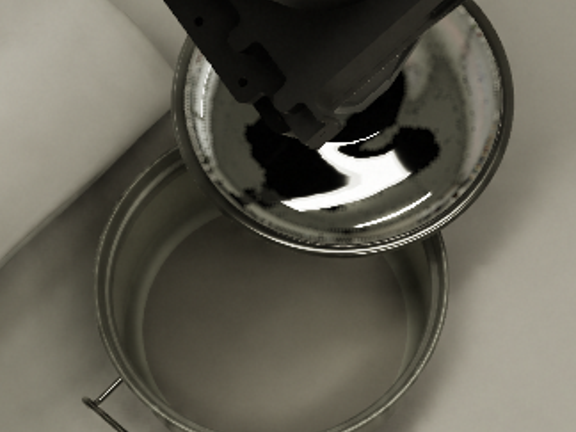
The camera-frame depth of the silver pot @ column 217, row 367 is 96.5 cm.
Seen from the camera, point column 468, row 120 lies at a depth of 92.4 cm.
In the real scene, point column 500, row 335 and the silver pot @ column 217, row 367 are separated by 8.2 cm, point to point.
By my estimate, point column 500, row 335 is 96.7 cm from the camera.
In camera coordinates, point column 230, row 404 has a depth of 96.1 cm.
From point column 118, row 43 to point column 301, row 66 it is 17.7 cm.
